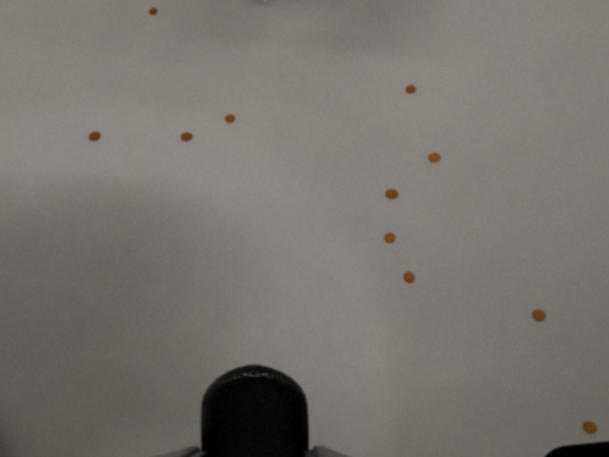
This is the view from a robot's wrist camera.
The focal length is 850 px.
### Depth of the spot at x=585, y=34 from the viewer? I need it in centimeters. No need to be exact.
Around 34 centimeters.

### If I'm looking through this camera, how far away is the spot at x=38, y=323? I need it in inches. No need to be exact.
About 10 inches.

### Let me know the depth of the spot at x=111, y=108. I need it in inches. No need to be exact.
That's 12 inches.

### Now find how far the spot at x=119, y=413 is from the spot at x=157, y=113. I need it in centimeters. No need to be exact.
About 12 centimeters apart.

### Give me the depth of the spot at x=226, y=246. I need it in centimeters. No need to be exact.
That's 28 centimeters.

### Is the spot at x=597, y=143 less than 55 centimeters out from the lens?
Yes

